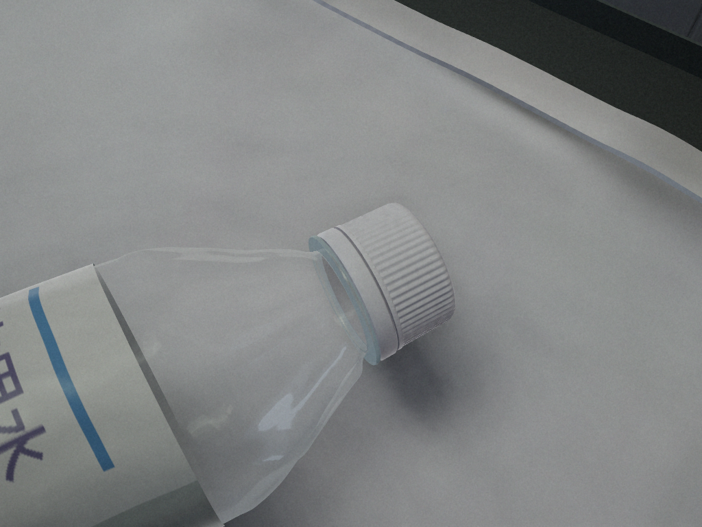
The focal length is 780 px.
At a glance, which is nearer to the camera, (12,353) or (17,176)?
(12,353)

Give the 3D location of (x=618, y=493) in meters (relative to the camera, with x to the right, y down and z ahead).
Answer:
(0.069, 0.059, 0.201)

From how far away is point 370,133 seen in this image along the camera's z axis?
245 millimetres

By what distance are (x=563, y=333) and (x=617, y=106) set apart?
3.073 feet

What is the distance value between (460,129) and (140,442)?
0.479 ft

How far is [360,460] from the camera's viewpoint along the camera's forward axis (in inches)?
8.36

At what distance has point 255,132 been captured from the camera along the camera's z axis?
250 millimetres

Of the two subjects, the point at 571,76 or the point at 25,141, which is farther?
the point at 571,76

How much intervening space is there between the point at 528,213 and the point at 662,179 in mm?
39

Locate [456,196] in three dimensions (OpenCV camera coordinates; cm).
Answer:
(3.2, -2.0, 23.4)

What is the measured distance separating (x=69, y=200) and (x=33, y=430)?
0.432ft

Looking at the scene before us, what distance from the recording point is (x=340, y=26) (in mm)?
260

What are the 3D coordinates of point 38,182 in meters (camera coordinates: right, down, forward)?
(-0.101, -0.026, 0.252)

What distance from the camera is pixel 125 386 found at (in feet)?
0.45

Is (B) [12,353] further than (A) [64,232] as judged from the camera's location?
No

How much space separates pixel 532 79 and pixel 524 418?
104 millimetres

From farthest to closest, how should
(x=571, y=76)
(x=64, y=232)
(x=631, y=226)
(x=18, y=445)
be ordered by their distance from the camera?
(x=571, y=76) > (x=64, y=232) > (x=631, y=226) > (x=18, y=445)

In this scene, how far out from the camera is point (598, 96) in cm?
107.8

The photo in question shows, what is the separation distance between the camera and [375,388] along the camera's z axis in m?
0.22

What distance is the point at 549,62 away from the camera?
1104 mm

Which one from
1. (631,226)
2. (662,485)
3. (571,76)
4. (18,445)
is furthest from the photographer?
(571,76)

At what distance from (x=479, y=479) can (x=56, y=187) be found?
0.521ft

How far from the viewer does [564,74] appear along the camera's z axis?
1.09 m
